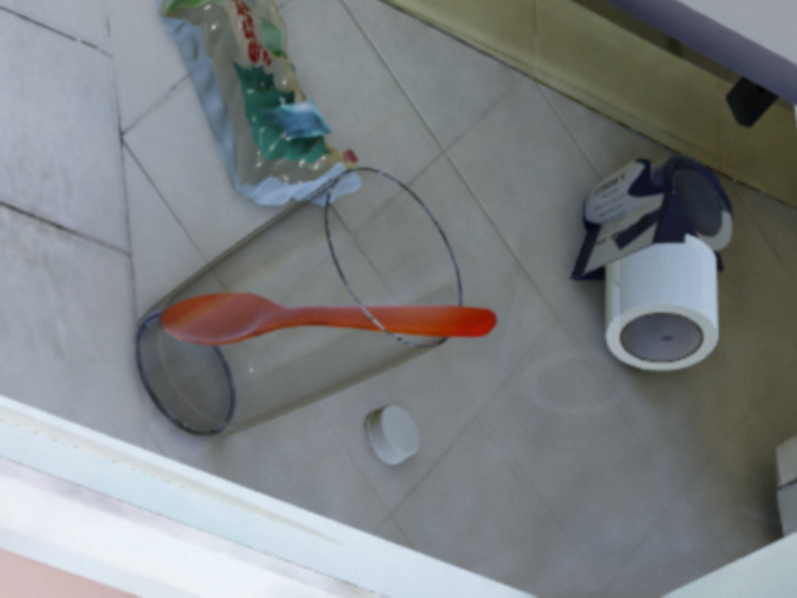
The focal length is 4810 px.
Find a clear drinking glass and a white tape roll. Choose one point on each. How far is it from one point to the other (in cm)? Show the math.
Clear drinking glass: at (231, 335), depth ≈ 210.3 cm
White tape roll: at (651, 280), depth ≈ 243.1 cm
Difference across the image ≈ 16.5 cm
Depth difference = 243.1 − 210.3 = 32.8 cm
Straight-line distance = √(difference across the image² + depth difference²) = √(16.5² + 32.8²) = 36.7 cm
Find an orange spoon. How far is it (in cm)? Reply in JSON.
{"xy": [406, 322], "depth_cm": 211.0}
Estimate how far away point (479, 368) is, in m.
2.35
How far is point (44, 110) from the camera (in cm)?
217.1
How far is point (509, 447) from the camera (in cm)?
234.5
